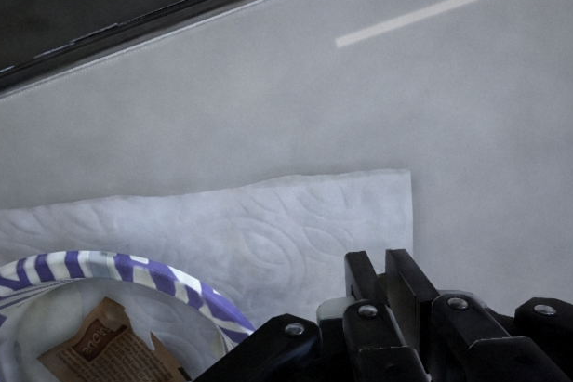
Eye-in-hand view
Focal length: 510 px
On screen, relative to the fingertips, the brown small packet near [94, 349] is lower.
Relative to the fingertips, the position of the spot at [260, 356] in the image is lower.
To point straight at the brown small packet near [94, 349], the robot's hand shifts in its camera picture down.
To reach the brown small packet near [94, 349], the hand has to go left.
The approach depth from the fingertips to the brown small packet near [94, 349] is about 6.4 centimetres.
